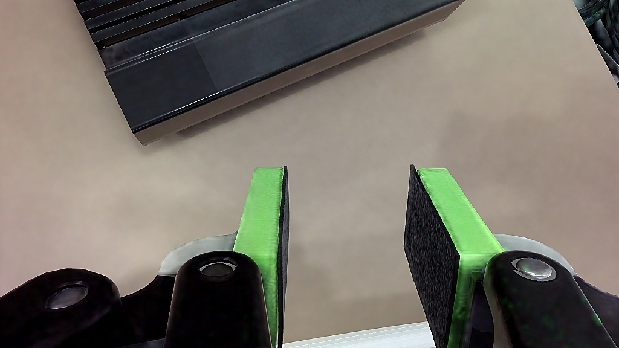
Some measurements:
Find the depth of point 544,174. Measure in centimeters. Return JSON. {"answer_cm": 28}
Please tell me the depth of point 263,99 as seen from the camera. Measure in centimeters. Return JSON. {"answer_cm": 26}
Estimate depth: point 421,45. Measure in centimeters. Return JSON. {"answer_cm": 28}
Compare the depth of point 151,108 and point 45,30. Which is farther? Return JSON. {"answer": "point 45,30"}
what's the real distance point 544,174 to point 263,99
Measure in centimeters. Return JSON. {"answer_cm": 18}
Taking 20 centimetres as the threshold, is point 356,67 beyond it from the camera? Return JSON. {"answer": true}
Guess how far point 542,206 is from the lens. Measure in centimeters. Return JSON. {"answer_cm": 28}
